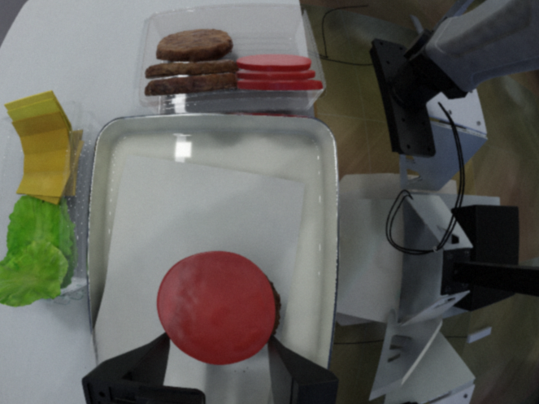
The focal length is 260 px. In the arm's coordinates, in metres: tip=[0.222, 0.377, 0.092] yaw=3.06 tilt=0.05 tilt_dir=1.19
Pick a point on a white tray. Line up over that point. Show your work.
White tray: pixel (307, 162)
Where the gripper would land: (222, 321)
Error right in the picture: about 0.091 m
Error up in the picture: about 0.156 m
Picture right, in the arm's axes = (cos(yaw), sin(yaw)) = (cos(3.06), sin(3.06)) = (-0.997, 0.082)
Picture up, in the arm's axes = (-sin(yaw), cos(yaw)) = (-0.082, -0.997)
Move = error right * picture right + error up * picture up = 0.091 * (-0.997, 0.082) + 0.156 * (-0.082, -0.997) = (-0.104, -0.148) m
Goal = tip + move = (0.222, 0.377) + (-0.104, -0.148) = (0.118, 0.229) m
Distance to move = sqrt((-0.104)^2 + (-0.148)^2) = 0.181 m
Lined up before moving (within 0.02 m)? 0.181 >= 0.02, so no
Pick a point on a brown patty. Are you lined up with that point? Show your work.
Brown patty: pixel (171, 45)
Where the gripper would land: (222, 321)
Error right in the picture: about -0.058 m
Error up in the picture: about 0.280 m
Picture right, in the arm's axes = (cos(yaw), sin(yaw)) = (cos(3.06), sin(3.06)) = (-0.997, 0.082)
Picture up, in the arm's axes = (-sin(yaw), cos(yaw)) = (-0.082, -0.997)
Move = error right * picture right + error up * picture up = -0.058 * (-0.997, 0.082) + 0.280 * (-0.082, -0.997) = (0.035, -0.284) m
Goal = tip + move = (0.222, 0.377) + (0.035, -0.284) = (0.257, 0.093) m
Distance to move = sqrt(0.035^2 + (-0.284)^2) = 0.286 m
Lined up (within 0.02 m)? 0.286 >= 0.02, so no
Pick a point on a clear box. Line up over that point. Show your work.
Clear box: pixel (87, 157)
Where the gripper would land: (222, 321)
Error right in the picture: about -0.136 m
Error up in the picture: about 0.153 m
Picture right, in the arm's axes = (cos(yaw), sin(yaw)) = (cos(3.06), sin(3.06)) = (-0.997, 0.082)
Picture up, in the arm's axes = (-sin(yaw), cos(yaw)) = (-0.082, -0.997)
Move = error right * picture right + error up * picture up = -0.136 * (-0.997, 0.082) + 0.153 * (-0.082, -0.997) = (0.123, -0.164) m
Goal = tip + move = (0.222, 0.377) + (0.123, -0.164) = (0.345, 0.213) m
Distance to move = sqrt(0.123^2 + (-0.164)^2) = 0.205 m
Lined up before moving (within 0.02 m)? 0.205 >= 0.02, so no
